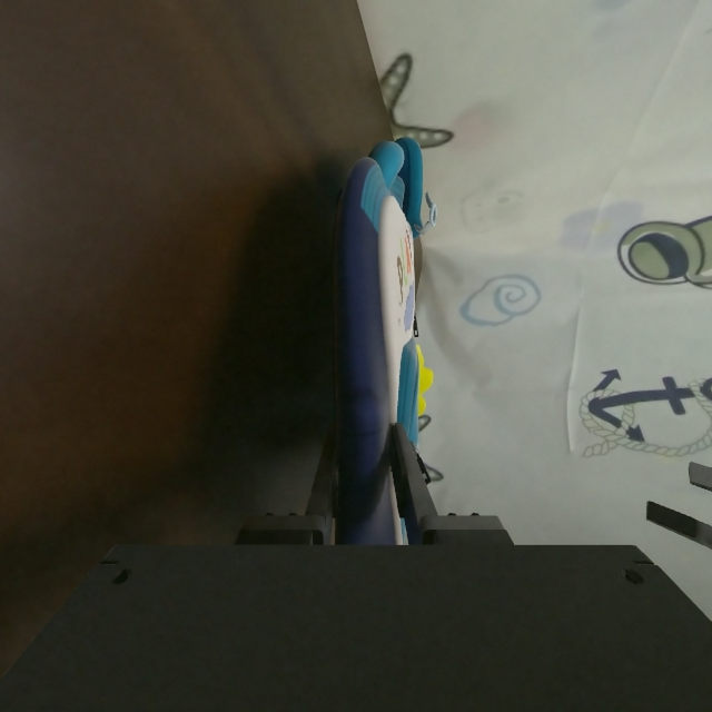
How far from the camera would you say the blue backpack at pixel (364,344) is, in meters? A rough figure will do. roughly 0.16 m
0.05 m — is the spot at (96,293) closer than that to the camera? no
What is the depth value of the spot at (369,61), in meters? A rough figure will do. roughly 0.34 m
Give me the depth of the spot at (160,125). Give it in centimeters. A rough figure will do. roughly 15 cm
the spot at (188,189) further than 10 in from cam no
